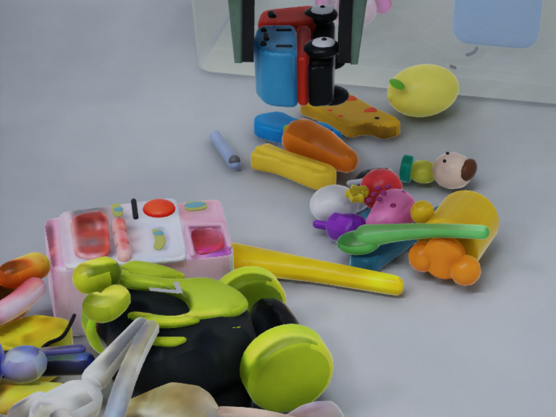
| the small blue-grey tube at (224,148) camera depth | 43.7 in |
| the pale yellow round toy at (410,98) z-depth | 45.3 in |
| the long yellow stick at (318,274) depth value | 37.6 in |
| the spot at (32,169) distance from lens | 43.2 in |
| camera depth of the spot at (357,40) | 36.8 in |
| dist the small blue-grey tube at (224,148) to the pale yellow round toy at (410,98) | 6.0 in |
